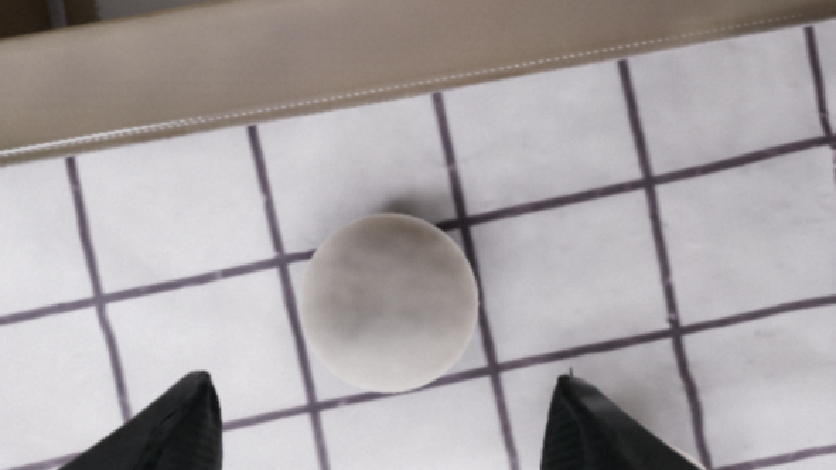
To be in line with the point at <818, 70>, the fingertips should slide 4 inches to the right.
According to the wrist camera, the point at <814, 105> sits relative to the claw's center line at 2 inches up.
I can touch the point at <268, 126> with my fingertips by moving 1 inch to the left, 2 inches up and 3 inches forward.
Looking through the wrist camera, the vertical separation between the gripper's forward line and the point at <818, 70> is 2 inches up.
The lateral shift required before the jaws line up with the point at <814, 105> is 4 inches to the right.
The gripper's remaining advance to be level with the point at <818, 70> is 3 inches.
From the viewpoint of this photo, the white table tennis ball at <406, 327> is 5 inches away.
